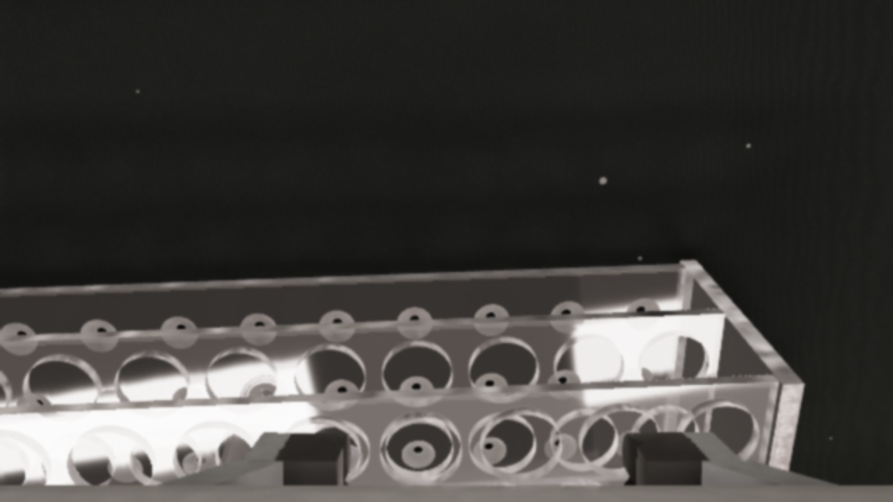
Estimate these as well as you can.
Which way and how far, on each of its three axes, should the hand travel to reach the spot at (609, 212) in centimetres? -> It's 4.3 cm right, 4.1 cm up and 11.3 cm forward.
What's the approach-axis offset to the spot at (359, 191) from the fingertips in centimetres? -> That'd be 10.6 cm.
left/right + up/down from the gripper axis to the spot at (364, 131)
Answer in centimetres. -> To center the spot at (364, 131) on the tool axis, the gripper moves 3.1 cm left and 6.4 cm up.
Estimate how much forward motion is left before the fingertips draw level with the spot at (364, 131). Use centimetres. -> That'd be 10.1 cm.
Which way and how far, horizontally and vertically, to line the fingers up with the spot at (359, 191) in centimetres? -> Needs 3.3 cm left and 4.7 cm up to point at the spot at (359, 191).
